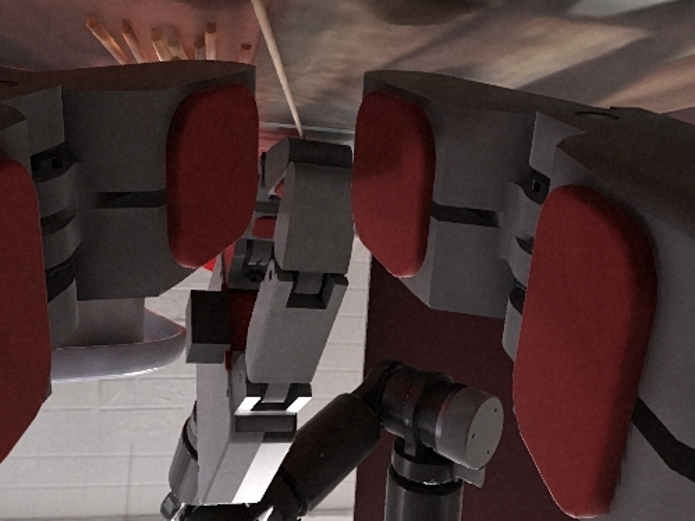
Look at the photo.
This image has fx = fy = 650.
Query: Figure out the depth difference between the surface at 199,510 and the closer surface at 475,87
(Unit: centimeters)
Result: 46.2 cm.
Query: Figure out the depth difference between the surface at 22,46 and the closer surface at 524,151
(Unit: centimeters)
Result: 7.5 cm.
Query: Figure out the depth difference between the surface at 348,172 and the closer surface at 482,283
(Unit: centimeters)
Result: 21.1 cm.
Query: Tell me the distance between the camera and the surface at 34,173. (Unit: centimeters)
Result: 8.9 cm.
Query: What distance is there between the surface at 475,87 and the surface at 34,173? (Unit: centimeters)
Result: 7.7 cm.
